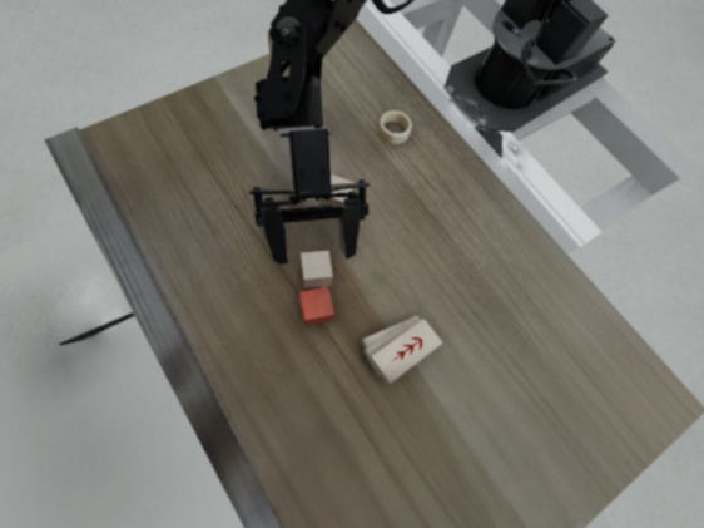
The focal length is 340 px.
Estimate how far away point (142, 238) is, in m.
0.36
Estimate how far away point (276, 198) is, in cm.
39.3
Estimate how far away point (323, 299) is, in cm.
32.8
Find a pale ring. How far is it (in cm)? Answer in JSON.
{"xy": [398, 117], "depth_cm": 43.3}
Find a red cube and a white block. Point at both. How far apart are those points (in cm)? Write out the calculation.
Red cube: pixel (320, 314), depth ~ 32.2 cm
White block: pixel (425, 339), depth ~ 30.6 cm
Gap across the image ~ 9.7 cm
Depth gap = 32.2 - 30.6 = 1.6 cm
Straight-line distance = sqrt(gap across the image**2 + depth gap**2) = sqrt(9.7**2 + 1.6**2) = 9.8 cm
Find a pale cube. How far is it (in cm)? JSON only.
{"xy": [321, 272], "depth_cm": 33.5}
